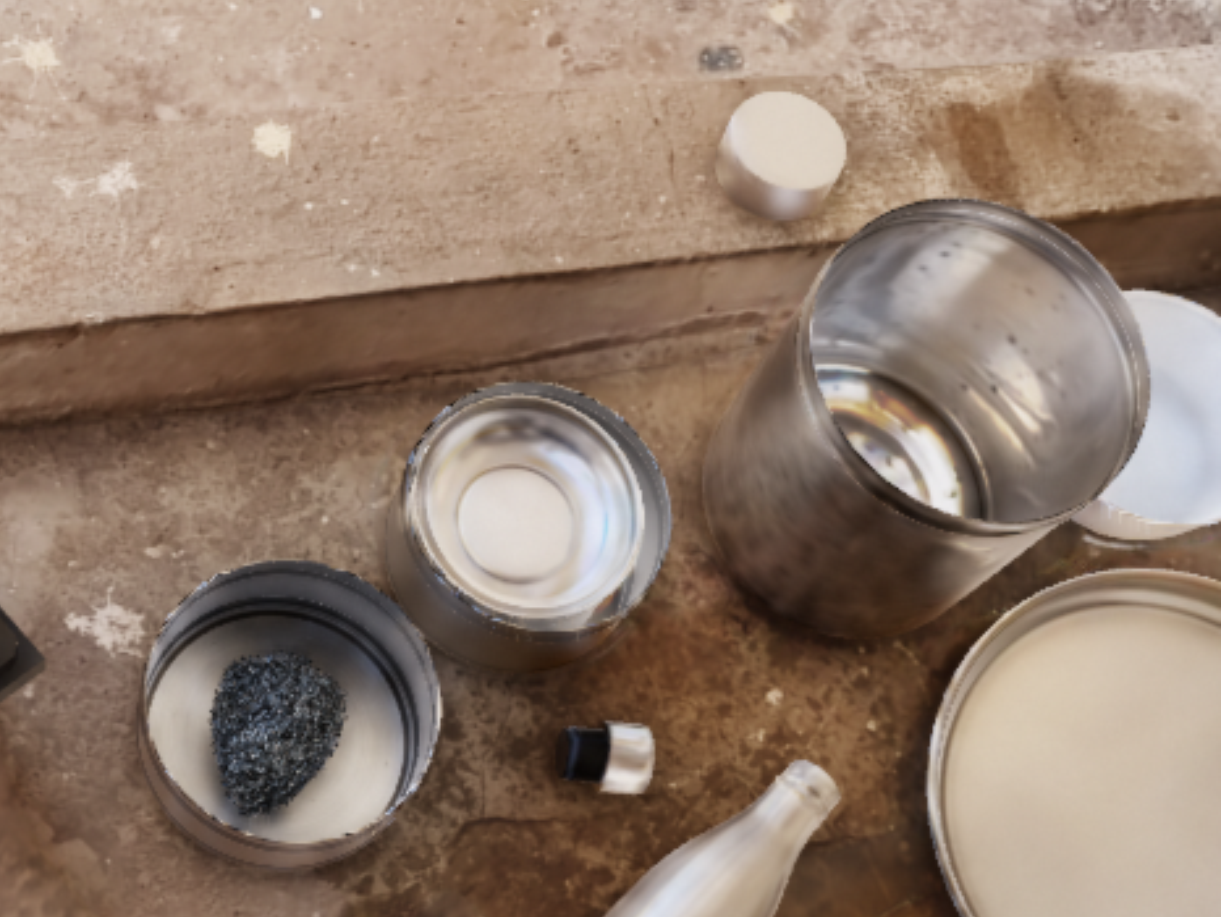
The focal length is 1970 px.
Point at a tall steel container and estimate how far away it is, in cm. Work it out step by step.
Location: (960, 310)
Endpoints: (749, 591), (1089, 251)
Size in pixels = sqrt((1089 - 749)^2 + (591 - 251)^2) = 481 px
True size: about 24.0 cm
Depth = focal length * true size / size in pixels = 1970 * 24.0 / 481 = 98.3 cm
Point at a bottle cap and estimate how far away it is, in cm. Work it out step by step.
Location: (627, 763)
Endpoints: (555, 757), (654, 757)
Size in pixels = 654 - 555 = 99 px
True size: about 5.1 cm
Depth = focal length * true size / size in pixels = 1970 * 5.1 / 99 = 101.5 cm
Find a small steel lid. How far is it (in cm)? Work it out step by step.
Location: (763, 142)
Endpoints: (752, 213), (808, 99)
Size in pixels = sqrt((808 - 752)^2 + (213 - 99)^2) = 127 px
True size: about 6.9 cm
Depth = focal length * true size / size in pixels = 1970 * 6.9 / 127 = 107.0 cm
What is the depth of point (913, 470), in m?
1.121
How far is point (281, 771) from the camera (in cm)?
97.5
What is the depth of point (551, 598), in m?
1.000
